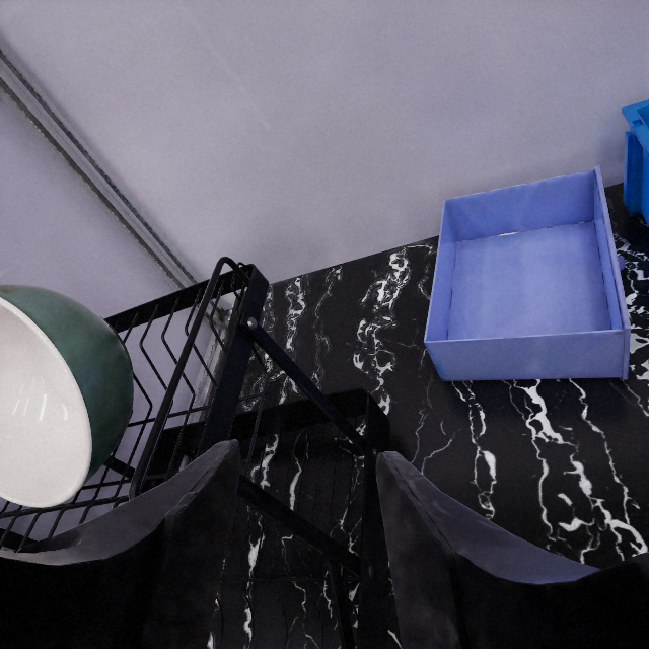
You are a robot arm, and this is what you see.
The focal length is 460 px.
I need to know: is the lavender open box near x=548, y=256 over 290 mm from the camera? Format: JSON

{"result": true}

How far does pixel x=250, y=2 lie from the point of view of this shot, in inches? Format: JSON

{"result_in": 18.4}

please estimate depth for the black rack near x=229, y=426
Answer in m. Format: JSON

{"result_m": 0.256}

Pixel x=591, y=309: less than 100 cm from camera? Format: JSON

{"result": true}

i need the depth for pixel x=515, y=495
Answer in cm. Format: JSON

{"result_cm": 39.3}

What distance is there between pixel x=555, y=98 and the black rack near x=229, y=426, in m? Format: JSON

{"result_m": 0.514}

